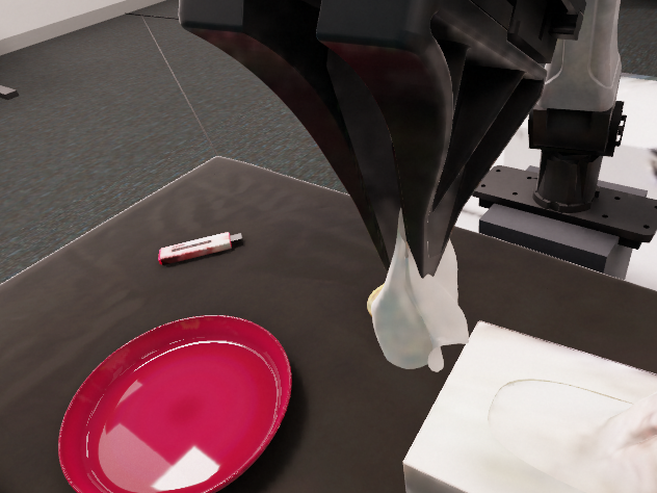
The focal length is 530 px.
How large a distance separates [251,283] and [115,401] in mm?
176

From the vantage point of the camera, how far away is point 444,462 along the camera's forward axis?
269 mm

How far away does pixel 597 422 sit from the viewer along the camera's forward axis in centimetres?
27.4

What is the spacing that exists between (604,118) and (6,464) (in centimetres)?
58.5

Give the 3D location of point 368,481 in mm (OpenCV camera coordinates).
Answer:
(28, 166, 370)

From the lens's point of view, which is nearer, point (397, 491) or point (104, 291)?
point (397, 491)

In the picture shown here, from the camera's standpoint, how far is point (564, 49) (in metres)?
0.43

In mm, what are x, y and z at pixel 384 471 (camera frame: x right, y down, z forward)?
(40, 161, 373)

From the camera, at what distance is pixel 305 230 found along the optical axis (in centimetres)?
63.2

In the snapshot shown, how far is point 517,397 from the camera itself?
0.29m

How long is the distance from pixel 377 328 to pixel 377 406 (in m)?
0.21

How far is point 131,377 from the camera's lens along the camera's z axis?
1.572 ft

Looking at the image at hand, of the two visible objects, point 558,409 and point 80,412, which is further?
point 80,412

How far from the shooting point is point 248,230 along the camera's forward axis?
65.0cm

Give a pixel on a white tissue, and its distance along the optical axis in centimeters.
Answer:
[418,320], 20.8 centimeters

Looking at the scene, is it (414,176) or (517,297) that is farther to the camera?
(517,297)

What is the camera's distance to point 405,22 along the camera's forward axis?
8.8 cm

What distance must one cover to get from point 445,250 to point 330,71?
0.09 meters

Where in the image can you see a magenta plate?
[124, 433]
